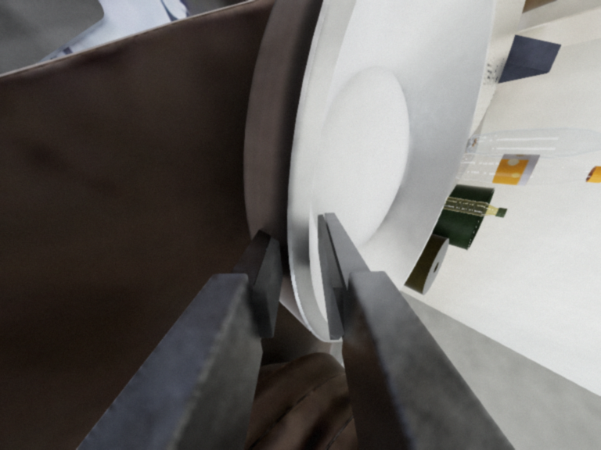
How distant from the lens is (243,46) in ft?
0.312

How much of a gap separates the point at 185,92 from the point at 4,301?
111 mm

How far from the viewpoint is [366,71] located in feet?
0.357

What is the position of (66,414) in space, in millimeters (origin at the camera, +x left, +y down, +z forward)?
(120, 97, 93)

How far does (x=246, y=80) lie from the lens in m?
0.101

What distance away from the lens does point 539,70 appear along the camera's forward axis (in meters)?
0.380

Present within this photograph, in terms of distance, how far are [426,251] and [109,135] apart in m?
1.327

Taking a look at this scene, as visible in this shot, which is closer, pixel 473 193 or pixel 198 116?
pixel 198 116

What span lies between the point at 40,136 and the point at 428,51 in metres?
0.208

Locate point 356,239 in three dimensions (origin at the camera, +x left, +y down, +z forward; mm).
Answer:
(-53, 14, 170)

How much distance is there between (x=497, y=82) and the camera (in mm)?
299

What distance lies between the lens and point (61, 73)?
0.206ft

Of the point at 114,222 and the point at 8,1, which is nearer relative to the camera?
the point at 114,222

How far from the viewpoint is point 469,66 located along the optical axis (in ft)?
0.461

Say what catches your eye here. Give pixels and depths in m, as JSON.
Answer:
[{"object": "small oil bottle", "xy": [493, 210], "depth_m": 0.430}, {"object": "clear plastic bottle", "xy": [543, 164], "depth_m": 0.352}]

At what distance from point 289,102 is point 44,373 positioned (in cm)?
15.6

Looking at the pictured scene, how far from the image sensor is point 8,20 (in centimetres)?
42.1

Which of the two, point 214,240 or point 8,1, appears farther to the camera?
point 8,1
